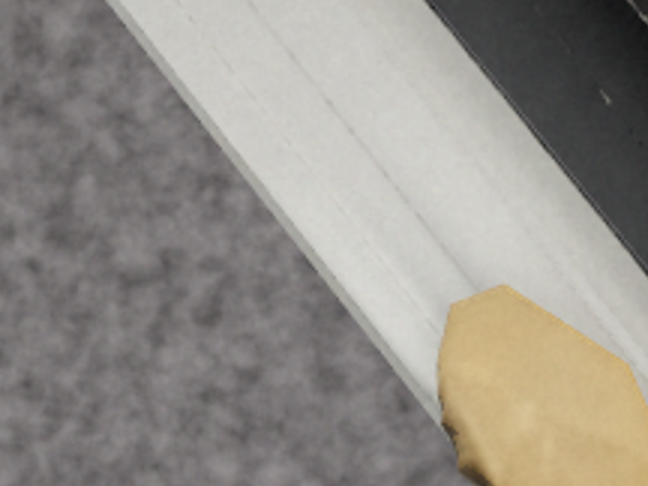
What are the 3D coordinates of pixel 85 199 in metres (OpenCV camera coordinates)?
(-0.060, -0.011, 1.137)

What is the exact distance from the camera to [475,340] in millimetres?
487

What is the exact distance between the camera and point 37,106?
114.3cm

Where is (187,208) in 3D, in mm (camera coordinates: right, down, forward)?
(-34, -9, 1134)

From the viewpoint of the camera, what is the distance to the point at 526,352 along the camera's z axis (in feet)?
1.59

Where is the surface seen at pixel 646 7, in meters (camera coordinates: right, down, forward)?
(0.034, -0.025, 0.474)

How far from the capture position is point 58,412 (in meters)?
1.12

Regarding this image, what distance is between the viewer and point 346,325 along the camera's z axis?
1.12 metres

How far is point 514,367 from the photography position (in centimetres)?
48.5

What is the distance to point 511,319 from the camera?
48.7 centimetres

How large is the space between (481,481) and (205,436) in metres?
0.64

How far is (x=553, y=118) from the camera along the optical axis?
1.617 ft

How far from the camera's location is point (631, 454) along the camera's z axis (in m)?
0.48
